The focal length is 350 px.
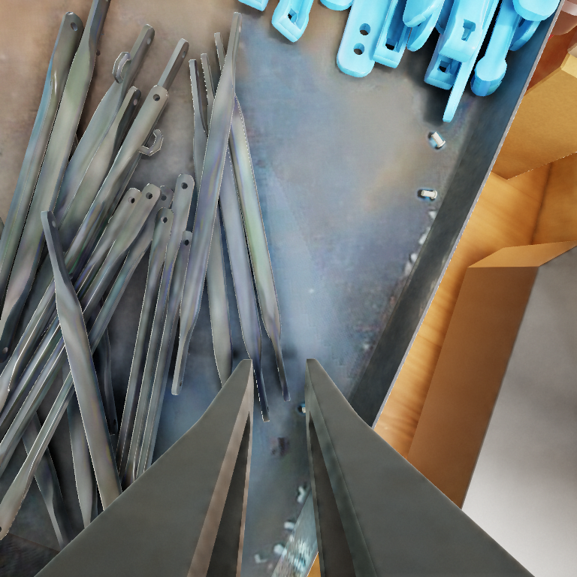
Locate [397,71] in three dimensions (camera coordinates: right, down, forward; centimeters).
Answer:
(3.6, -7.0, 11.4)

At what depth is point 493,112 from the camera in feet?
0.357

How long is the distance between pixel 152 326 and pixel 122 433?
0.036 m

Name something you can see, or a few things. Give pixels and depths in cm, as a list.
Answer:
- gray strip [76,89]: 10.5 cm
- blue strip [394,37]: 10.9 cm

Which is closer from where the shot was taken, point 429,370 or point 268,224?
point 268,224

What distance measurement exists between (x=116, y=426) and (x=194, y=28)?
13.1 cm

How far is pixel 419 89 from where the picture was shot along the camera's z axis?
4.51 inches

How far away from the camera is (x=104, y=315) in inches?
4.21

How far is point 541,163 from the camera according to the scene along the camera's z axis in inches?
26.27

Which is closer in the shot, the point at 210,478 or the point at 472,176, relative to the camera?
the point at 210,478

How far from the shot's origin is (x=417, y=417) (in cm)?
80.6

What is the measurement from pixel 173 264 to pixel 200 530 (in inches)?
3.15

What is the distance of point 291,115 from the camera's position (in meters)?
0.114

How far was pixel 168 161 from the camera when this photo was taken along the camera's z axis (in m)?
0.114

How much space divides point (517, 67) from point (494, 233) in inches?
31.05

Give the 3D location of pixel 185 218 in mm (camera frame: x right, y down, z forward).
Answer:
(-33, -22, 111)

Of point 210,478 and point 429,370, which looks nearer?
point 210,478

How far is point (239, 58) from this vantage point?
113 millimetres
